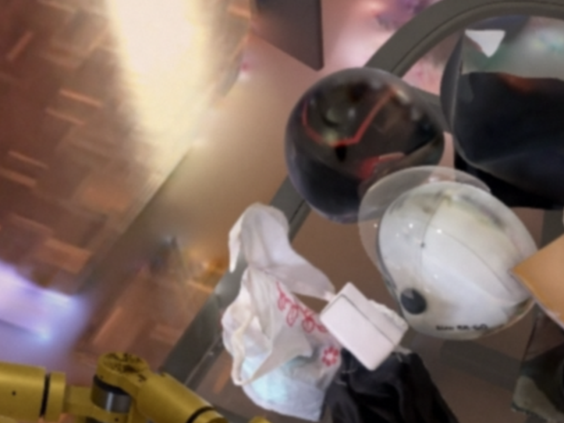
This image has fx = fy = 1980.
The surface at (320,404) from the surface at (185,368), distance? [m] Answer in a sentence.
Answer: Measured point to point, the surface at (320,404) and the surface at (185,368) are 0.25 m apart.
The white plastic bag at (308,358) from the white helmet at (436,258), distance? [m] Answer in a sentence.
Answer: Measured point to point, the white plastic bag at (308,358) and the white helmet at (436,258) are 0.26 m apart.
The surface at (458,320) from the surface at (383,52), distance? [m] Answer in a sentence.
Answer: Measured point to point, the surface at (458,320) and the surface at (383,52) are 0.72 m apart.
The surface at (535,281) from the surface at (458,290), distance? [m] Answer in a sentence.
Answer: Measured point to point, the surface at (535,281) and the surface at (458,290) are 0.13 m apart.
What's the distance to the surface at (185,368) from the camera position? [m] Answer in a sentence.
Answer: The camera sees the surface at (185,368) at a depth of 3.27 m.
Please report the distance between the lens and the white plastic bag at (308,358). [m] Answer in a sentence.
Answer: The camera sees the white plastic bag at (308,358) at a depth of 3.18 m.
